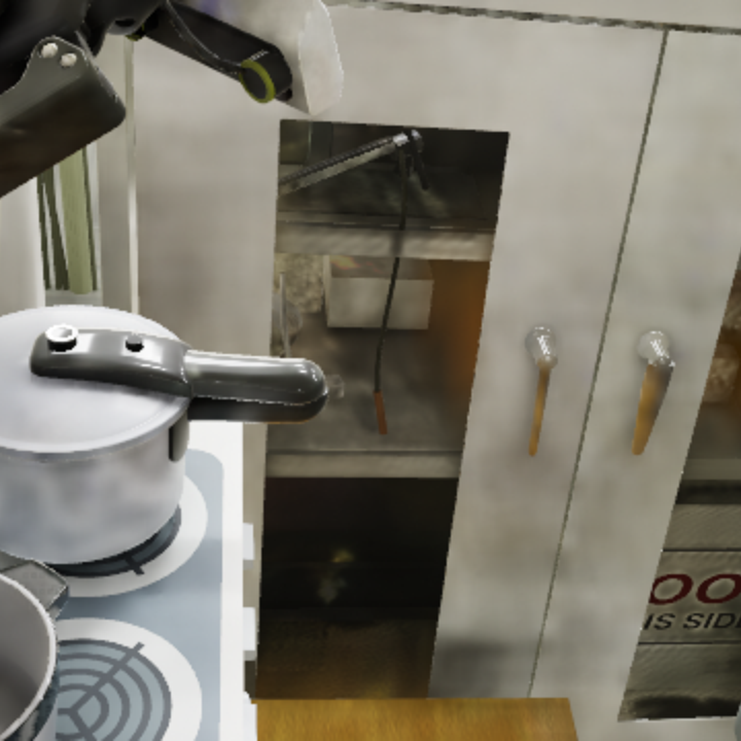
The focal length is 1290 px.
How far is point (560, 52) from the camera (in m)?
1.05
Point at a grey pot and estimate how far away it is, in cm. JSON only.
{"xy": [23, 445], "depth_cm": 61.6}
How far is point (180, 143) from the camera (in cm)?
105.0
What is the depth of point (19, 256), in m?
1.39
